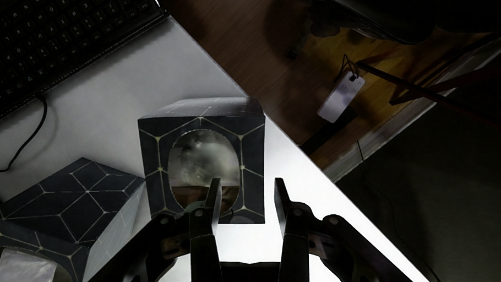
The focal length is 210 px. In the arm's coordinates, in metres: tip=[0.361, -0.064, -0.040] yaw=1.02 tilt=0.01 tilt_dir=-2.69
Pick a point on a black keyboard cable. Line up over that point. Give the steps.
Black keyboard cable: at (44, 101)
Spot straight below the gripper: (247, 173)
Error right in the picture ≈ -0.294 m
Error up in the picture ≈ 0.046 m
Picture right, in the arm's axes = (cos(yaw), sin(yaw)) = (cos(1.02), sin(1.02)) = (0.523, 0.852)
Picture up, in the arm's axes = (-sin(yaw), cos(yaw)) = (-0.852, 0.523)
Move = error right · picture right + error up · picture up = -0.294 · (0.523, 0.852) + 0.046 · (-0.852, 0.523) = (-0.193, -0.226) m
New position = tip + move = (0.361, -0.064) + (-0.193, -0.226) = (0.168, -0.290) m
Length of the move = √((-0.193)² + (-0.226)²) = 0.297 m
Already lined up (within 0.02 m)? 0.297 ≥ 0.02, so no
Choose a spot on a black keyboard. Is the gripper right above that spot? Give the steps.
Black keyboard: at (31, 16)
Spot straight below the gripper: (247, 173)
Error right in the picture ≈ -0.283 m
Error up in the picture ≈ 0.159 m
Picture right, in the arm's axes = (cos(yaw), sin(yaw)) = (cos(1.02), sin(1.02)) = (0.523, 0.852)
Picture up, in the arm's axes = (-sin(yaw), cos(yaw)) = (-0.852, 0.523)
Move = error right · picture right + error up · picture up = -0.283 · (0.523, 0.852) + 0.159 · (-0.852, 0.523) = (-0.283, -0.158) m
New position = tip + move = (0.361, -0.064) + (-0.283, -0.158) = (0.078, -0.222) m
Length of the move = √((-0.283)² + (-0.158)²) = 0.324 m
Lined up (within 0.02 m)? 0.324 ≥ 0.02, so no
